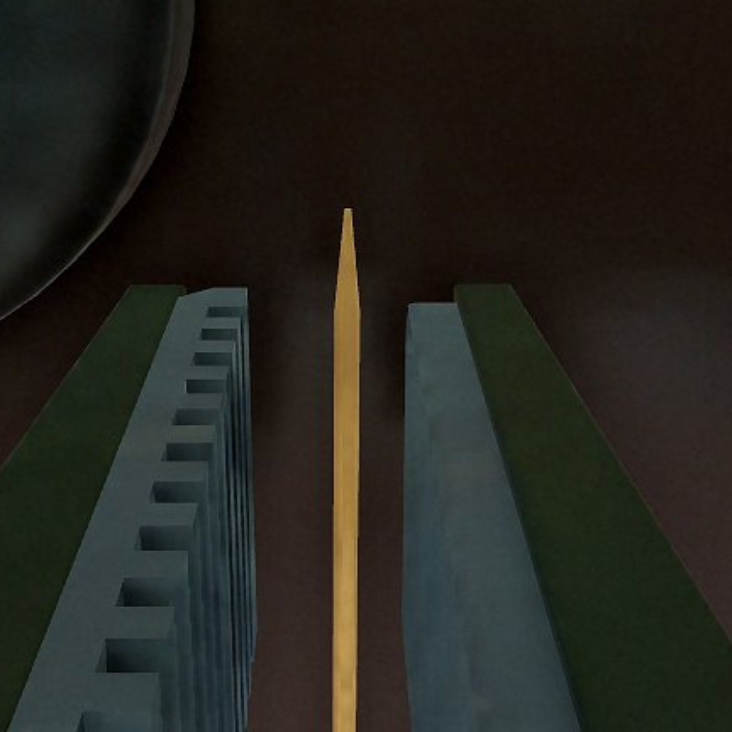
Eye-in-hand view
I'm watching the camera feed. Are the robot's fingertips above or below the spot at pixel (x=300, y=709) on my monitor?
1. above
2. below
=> 1
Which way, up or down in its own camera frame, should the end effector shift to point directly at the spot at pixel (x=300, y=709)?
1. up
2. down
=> 2
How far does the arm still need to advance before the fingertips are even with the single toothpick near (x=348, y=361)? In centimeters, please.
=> 1.7 cm
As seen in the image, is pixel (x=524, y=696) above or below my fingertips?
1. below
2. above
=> 1
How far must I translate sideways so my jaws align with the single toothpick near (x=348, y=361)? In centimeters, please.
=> 0.2 cm right
